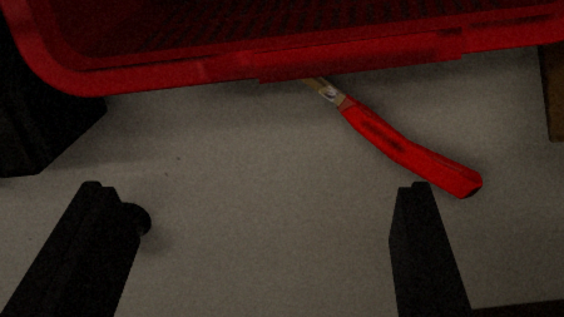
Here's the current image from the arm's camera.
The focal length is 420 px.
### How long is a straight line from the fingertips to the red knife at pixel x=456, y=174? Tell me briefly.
My estimate: 20.3 cm.

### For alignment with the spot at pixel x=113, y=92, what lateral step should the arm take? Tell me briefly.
6.7 cm to the left, more or less.

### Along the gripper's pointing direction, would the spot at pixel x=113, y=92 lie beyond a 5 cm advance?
yes

